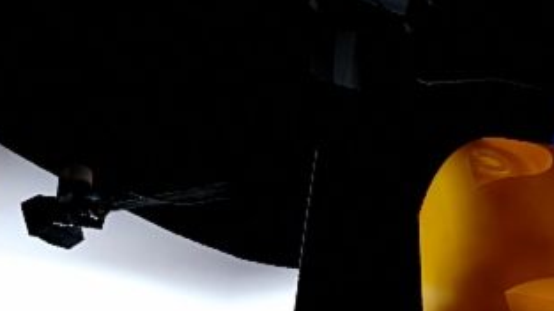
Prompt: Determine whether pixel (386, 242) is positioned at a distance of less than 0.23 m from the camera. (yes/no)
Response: yes

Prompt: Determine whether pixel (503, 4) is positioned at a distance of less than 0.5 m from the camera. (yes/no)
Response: yes

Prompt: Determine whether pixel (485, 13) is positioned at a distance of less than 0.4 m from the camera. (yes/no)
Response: yes

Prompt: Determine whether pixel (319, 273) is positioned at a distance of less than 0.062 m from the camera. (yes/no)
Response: no

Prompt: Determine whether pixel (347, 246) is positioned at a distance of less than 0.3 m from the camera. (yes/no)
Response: yes

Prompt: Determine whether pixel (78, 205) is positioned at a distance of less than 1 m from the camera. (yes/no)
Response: yes

